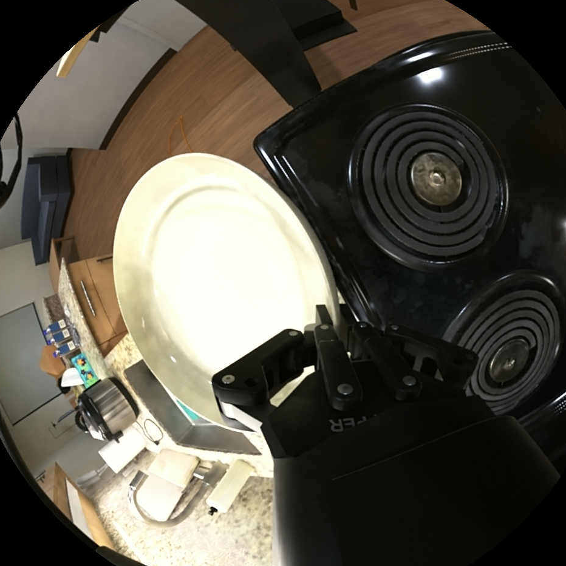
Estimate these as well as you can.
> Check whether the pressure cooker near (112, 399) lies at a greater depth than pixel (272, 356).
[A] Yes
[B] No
A
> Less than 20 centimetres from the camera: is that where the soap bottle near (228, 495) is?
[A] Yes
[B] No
B
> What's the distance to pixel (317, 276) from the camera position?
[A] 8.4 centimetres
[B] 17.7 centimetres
B
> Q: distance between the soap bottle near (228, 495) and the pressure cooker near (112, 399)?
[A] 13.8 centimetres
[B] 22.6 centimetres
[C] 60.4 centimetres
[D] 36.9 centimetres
C
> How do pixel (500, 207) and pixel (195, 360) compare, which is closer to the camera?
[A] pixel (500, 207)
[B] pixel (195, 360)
A
